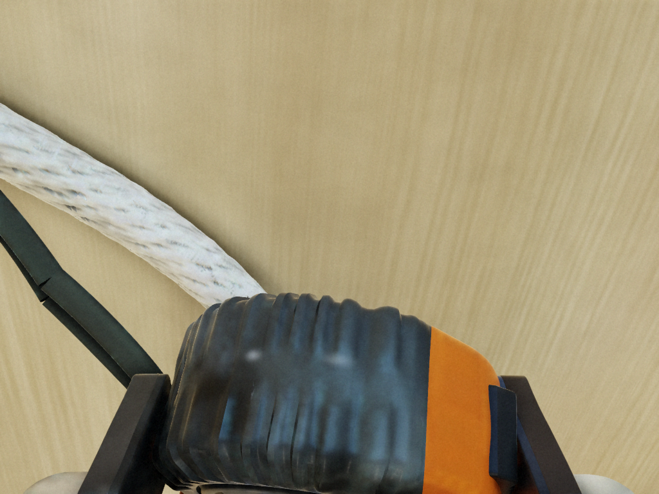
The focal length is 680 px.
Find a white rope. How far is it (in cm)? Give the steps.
Pixel: (109, 192)
Opposite edges: (108, 237), (141, 186)
Span in pixels = √((141 − 108)² + (237 − 186)²) = 61 px
Actual span ≈ 1.8 cm
Distance from the camera = focal length × actual span ÷ span in pixels = 680 × 1.8 ÷ 61 = 20.1 cm
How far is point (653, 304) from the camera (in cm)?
27.3
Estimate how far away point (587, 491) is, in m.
0.119
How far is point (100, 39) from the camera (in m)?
0.181
